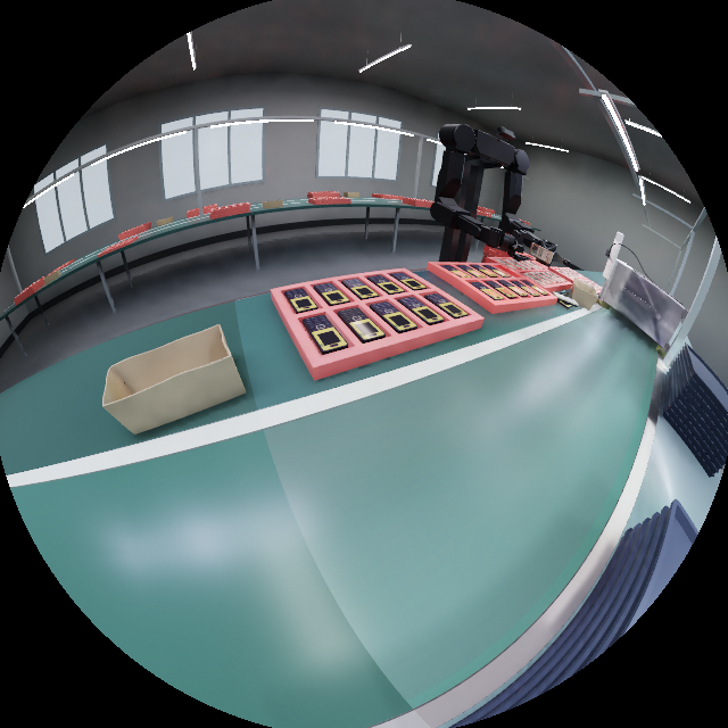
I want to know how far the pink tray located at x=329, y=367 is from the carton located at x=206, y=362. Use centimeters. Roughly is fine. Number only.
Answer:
23
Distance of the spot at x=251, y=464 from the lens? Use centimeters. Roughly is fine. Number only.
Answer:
29
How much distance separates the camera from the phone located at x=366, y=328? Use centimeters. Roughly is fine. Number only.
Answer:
47
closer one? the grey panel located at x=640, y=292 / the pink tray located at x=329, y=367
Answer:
pink tray
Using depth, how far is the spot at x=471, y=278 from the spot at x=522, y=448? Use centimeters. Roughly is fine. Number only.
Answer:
59
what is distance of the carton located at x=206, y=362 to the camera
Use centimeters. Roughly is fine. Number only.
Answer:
40
